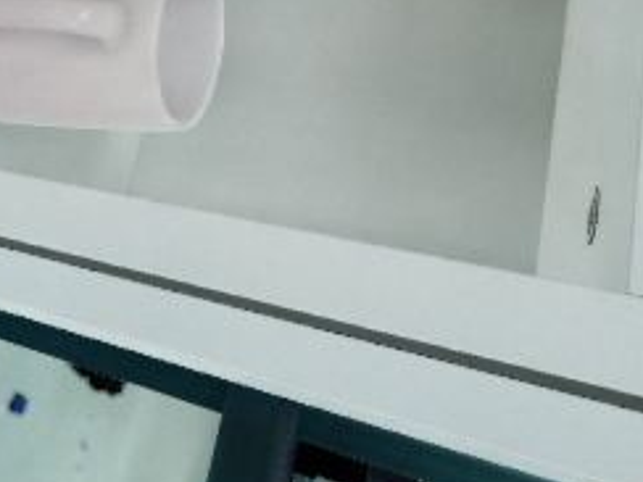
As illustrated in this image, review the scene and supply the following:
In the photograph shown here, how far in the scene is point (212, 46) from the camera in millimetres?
308

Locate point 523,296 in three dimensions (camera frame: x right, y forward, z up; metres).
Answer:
(0.038, 0.177, -0.010)

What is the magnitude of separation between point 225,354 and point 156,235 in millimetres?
34

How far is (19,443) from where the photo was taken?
908mm

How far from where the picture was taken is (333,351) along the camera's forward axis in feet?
0.59

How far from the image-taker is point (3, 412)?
3.015 feet

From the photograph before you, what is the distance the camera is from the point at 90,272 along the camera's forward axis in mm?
192

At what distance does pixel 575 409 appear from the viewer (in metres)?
0.17

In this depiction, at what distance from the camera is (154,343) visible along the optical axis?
0.18 metres

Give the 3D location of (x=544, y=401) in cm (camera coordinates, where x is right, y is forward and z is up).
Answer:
(4.0, 17.4, -3.0)

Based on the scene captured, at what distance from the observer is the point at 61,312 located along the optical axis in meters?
0.19

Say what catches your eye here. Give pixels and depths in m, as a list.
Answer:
- pink mug (54, 35): 0.245 m
